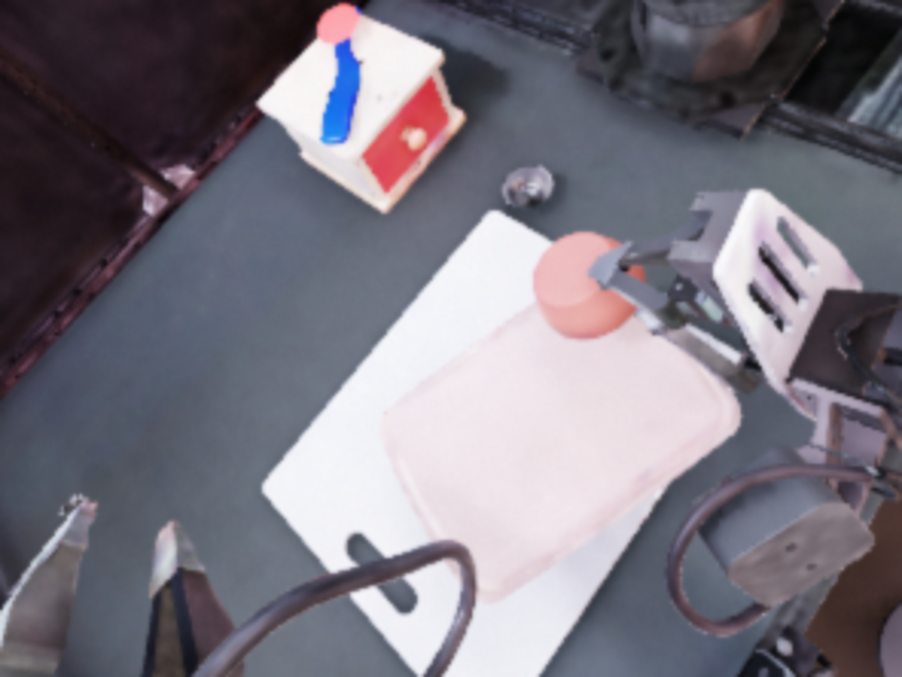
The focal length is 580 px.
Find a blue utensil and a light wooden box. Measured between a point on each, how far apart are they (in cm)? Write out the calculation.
Blue utensil: at (339, 132), depth ≈ 56.0 cm
Light wooden box: at (382, 157), depth ≈ 60.9 cm
Difference in the image plane ≈ 4.1 cm
Depth difference = 60.9 − 56.0 = 4.9 cm
Distance = √(difference in the image plane² + depth difference²) = √(4.1² + 4.9²) = 6.4 cm
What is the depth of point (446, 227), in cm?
62.3
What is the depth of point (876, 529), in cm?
101.0
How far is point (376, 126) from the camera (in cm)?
56.6
